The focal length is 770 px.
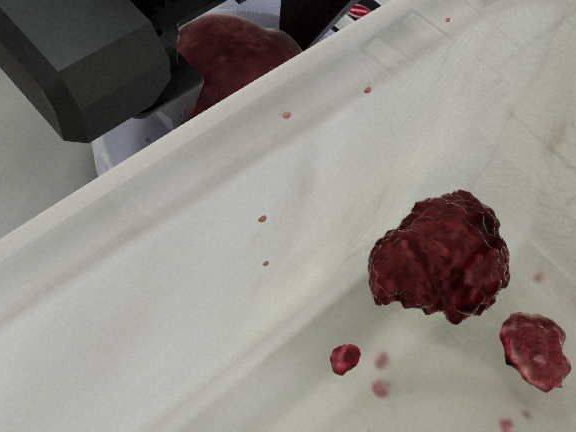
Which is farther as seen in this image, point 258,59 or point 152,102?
point 258,59

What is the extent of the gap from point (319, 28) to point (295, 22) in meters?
0.02

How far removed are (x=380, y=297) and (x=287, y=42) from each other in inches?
4.84

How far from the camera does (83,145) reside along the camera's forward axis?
1.295 ft

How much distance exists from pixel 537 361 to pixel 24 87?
248 mm

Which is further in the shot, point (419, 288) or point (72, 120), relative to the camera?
point (419, 288)

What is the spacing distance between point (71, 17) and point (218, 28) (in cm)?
9.8

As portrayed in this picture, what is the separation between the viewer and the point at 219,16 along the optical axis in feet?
1.11

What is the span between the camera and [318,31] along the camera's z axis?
1.114ft

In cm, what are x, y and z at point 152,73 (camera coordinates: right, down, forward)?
(-4.3, -4.5, 24.6)

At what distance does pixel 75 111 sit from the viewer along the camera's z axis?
235mm

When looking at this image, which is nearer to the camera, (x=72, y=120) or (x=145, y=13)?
(x=72, y=120)

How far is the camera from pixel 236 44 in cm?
32.5

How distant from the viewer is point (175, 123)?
1.017 feet

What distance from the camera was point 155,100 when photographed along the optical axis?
0.26 meters

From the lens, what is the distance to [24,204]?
1.230 ft

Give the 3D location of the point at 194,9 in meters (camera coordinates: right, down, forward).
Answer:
(-0.032, -0.070, 0.262)
